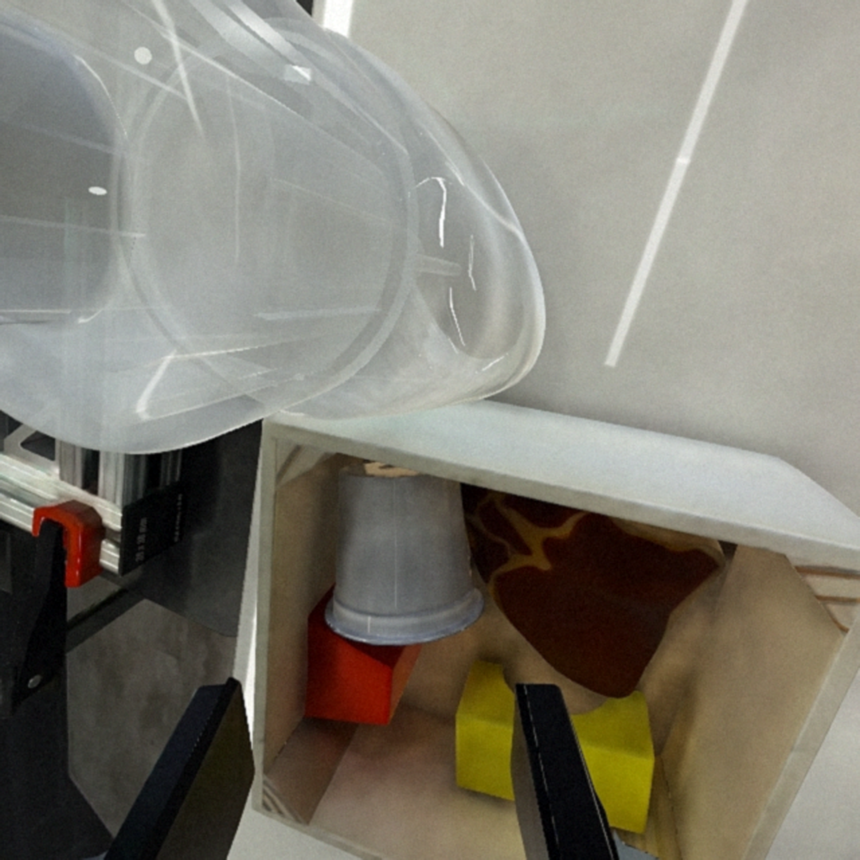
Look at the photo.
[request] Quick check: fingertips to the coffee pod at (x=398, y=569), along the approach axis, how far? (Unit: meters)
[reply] Approx. 0.048 meters.
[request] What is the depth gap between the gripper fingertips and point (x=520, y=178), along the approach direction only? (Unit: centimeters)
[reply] Approx. 9.0 centimeters.
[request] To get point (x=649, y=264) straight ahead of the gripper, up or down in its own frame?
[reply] Up.
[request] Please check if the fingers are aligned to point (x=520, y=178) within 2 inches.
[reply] No.
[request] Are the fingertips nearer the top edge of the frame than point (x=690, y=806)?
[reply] Yes.
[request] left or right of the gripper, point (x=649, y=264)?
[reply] Right.
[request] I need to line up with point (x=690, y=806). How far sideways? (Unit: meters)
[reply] 0.085 meters to the right.
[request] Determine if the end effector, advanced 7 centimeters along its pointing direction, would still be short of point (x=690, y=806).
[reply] No.
